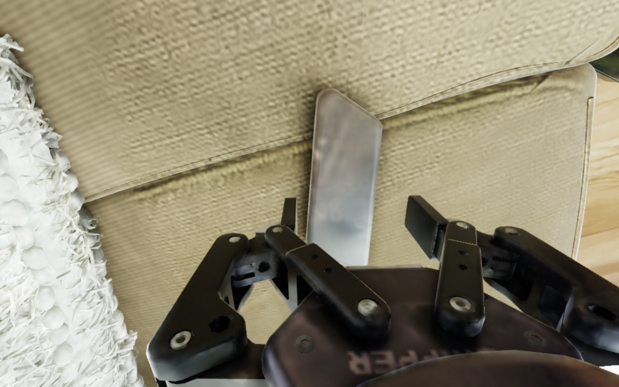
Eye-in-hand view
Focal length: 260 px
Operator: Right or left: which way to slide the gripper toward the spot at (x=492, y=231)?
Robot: right
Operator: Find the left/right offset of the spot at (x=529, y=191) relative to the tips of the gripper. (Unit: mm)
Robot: 149 mm to the right
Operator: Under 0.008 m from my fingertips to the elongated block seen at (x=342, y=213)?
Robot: no
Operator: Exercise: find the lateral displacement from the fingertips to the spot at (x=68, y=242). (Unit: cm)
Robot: 19.5 cm to the left
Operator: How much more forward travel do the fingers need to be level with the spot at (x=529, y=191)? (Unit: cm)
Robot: 3.3 cm
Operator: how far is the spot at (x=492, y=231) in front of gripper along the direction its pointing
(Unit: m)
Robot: 0.031 m
